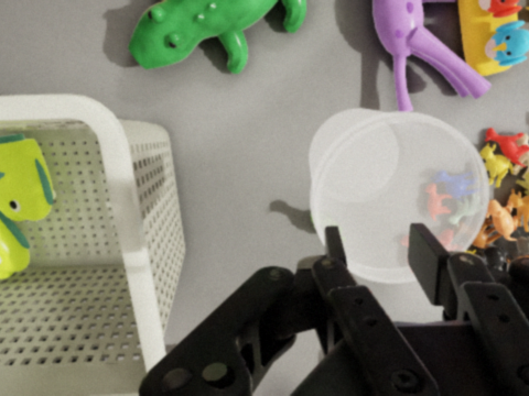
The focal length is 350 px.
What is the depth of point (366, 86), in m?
0.293
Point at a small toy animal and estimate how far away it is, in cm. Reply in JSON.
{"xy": [513, 153], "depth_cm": 29.6}
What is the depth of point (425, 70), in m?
0.291
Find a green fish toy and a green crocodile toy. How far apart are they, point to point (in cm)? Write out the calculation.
Green fish toy: at (27, 197), depth ≈ 27.2 cm
Green crocodile toy: at (165, 43), depth ≈ 24.9 cm
Offset in the image plane ≈ 16.0 cm
Depth offset = 27.2 - 24.9 = 2.3 cm
Distance = sqrt(offset in the image plane^2 + depth offset^2) = sqrt(16.0^2 + 2.3^2) = 16.2 cm
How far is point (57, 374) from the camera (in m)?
0.223
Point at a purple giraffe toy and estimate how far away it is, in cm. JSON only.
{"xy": [390, 15], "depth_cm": 25.1}
